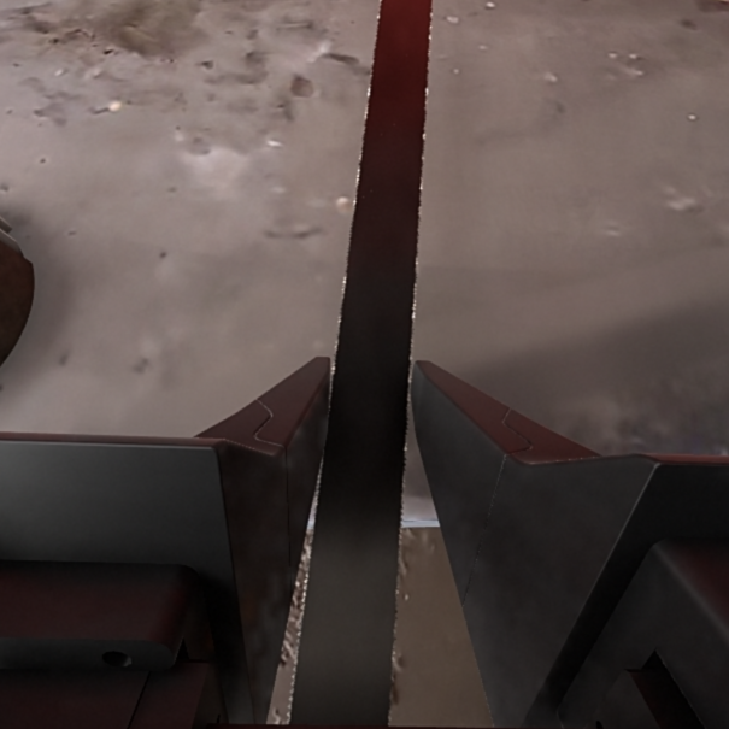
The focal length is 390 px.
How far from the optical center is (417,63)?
0.157 m

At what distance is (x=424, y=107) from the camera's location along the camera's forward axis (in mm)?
149

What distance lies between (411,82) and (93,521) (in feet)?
0.587

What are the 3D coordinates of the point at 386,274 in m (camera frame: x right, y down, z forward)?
(0.007, -0.029, 0.125)

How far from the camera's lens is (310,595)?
9.5 centimetres

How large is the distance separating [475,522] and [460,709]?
12.98 inches

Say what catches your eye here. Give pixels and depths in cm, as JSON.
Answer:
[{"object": "metal saw blade", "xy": [360, 442], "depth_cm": 10.7}]

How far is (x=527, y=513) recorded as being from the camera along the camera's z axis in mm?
53

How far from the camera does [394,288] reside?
12.4cm

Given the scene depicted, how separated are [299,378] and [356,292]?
0.047 metres

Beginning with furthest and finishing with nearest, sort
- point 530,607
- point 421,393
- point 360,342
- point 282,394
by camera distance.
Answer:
1. point 360,342
2. point 421,393
3. point 282,394
4. point 530,607

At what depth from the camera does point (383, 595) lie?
9.6 cm

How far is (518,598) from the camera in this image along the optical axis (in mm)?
56

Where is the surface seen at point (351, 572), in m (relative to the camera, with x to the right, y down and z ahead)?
(-0.004, 0.052, 0.097)

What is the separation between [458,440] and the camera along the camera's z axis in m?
0.074

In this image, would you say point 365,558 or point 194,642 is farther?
point 365,558

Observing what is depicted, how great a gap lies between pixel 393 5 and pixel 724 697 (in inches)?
9.03

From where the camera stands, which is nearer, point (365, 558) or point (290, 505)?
point (290, 505)
